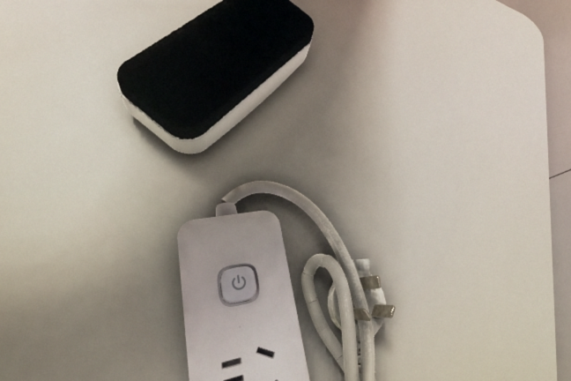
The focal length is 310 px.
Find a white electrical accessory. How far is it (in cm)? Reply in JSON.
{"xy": [345, 302], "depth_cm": 14.9}
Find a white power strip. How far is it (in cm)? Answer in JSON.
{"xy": [251, 265], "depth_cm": 14.1}
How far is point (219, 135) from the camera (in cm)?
18.8
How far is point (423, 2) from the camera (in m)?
0.299
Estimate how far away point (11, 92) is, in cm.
17.4
